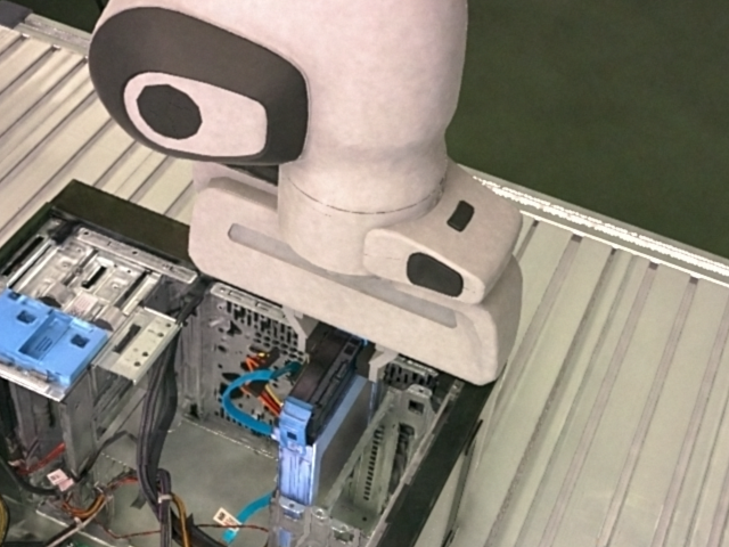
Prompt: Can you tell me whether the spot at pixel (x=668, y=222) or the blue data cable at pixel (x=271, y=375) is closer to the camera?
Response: The blue data cable at pixel (x=271, y=375), I think.

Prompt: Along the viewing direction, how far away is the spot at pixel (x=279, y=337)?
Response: Depth: 86.9 cm.

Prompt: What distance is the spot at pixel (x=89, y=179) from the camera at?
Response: Close to 116.8 cm.

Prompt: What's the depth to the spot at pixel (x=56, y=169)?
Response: Looks like 117.4 cm.

